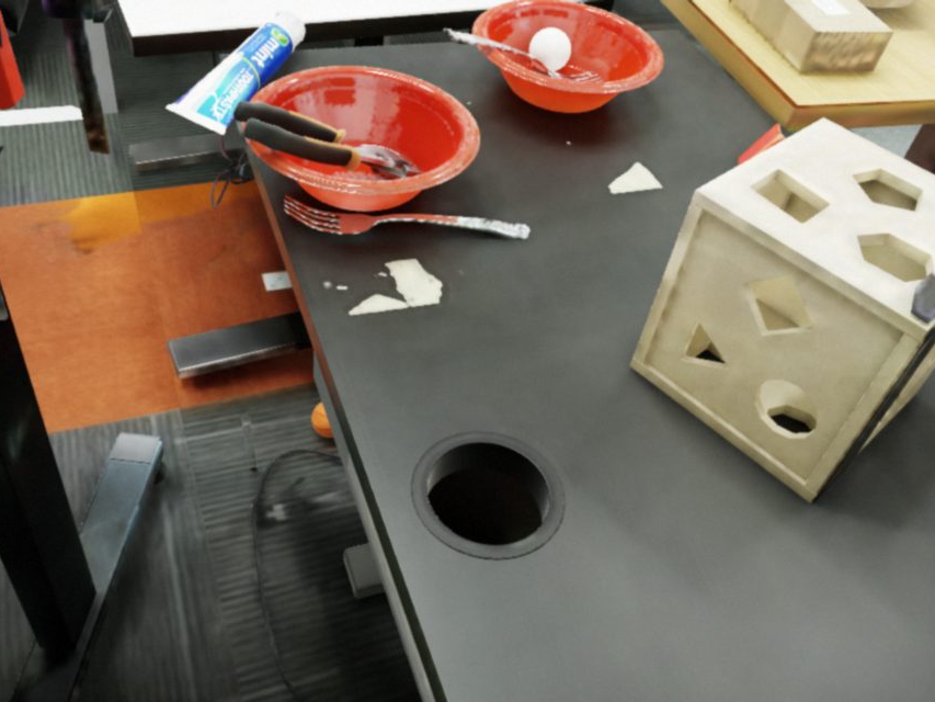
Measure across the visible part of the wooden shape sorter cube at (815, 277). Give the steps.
Actual span ≈ 19.7 cm
Edges: (709, 425), (902, 158)
Apparent span = √((902 - 709)² + (425 - 158)²) = 329 px
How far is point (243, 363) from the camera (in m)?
1.50
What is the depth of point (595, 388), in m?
0.56
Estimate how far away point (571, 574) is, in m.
0.46
